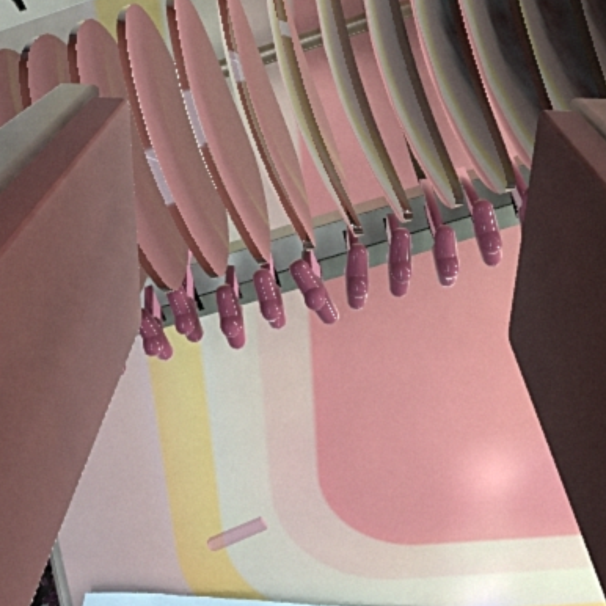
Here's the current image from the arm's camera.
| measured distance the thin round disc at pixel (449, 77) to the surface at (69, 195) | 119mm. |
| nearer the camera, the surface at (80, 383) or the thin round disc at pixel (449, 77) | The surface at (80, 383). |
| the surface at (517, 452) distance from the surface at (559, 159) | 271mm. |
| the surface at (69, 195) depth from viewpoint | 55mm. |
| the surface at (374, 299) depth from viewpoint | 283mm. |
